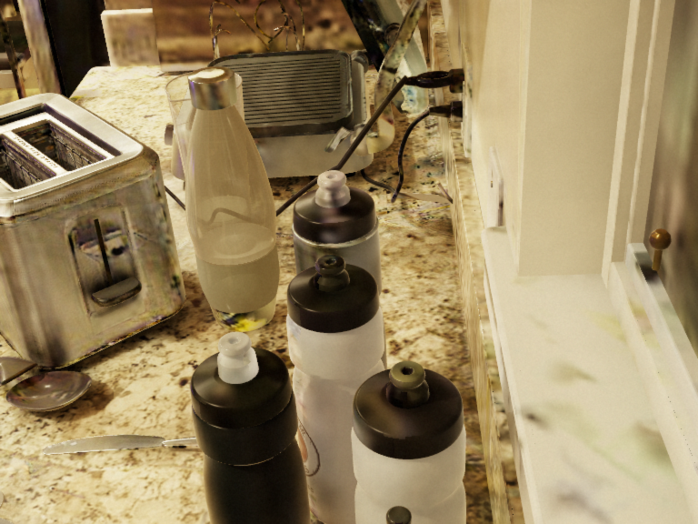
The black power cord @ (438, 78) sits 105.4 centimetres from the camera.
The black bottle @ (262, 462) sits 61.7 centimetres from the camera.
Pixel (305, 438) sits 71.1 centimetres from the camera.
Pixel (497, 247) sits 73.6 centimetres from the camera.
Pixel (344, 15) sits 161.4 centimetres from the camera.
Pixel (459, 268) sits 104.4 centimetres from the camera.
